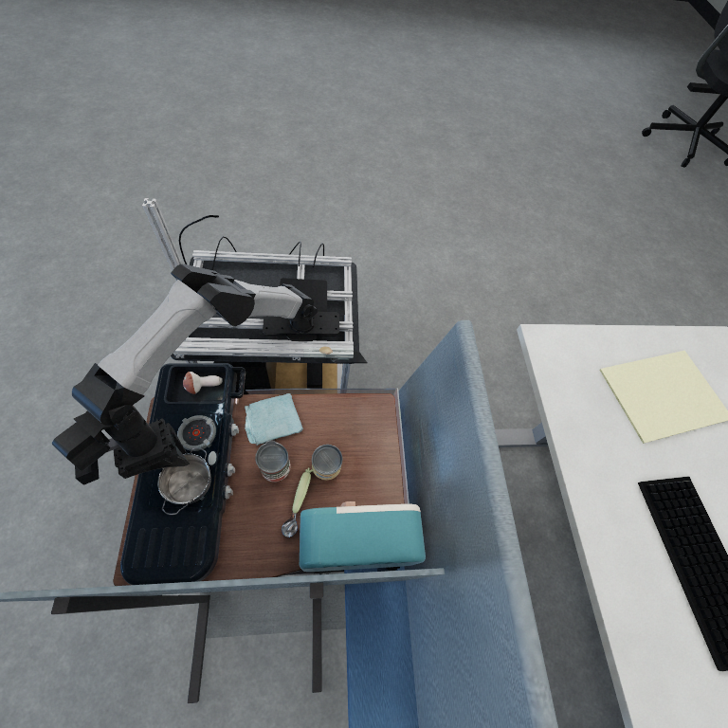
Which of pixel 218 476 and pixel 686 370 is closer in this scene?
pixel 218 476

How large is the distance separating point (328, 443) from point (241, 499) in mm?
224

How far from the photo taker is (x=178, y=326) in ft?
2.16

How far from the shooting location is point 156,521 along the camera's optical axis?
0.82 meters

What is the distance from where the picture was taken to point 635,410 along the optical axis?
3.468ft

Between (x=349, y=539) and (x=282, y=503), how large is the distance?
226 millimetres

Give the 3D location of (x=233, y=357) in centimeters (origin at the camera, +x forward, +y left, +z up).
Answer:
(110.0, 34.5, 1.6)

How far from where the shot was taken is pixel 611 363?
1130 mm

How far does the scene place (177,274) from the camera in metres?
0.67

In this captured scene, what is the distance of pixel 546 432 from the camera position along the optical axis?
103.2 cm

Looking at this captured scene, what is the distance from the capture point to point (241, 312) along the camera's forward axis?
74.4 centimetres

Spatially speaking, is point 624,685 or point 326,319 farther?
point 326,319

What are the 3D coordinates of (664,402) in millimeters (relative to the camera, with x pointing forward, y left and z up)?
(1078, -777, -99)

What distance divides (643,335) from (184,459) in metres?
1.24

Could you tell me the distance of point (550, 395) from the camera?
1062 millimetres

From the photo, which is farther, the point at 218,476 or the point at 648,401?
the point at 648,401

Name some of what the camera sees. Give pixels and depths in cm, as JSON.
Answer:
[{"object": "silver metal pot", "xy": [186, 484], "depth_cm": 84.5}, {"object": "black keyboard", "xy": [701, 541], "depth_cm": 90.0}, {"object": "light blue towel", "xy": [259, 416], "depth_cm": 98.3}, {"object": "tomato sauce can", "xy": [270, 469], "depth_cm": 85.9}]

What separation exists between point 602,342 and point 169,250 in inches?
44.23
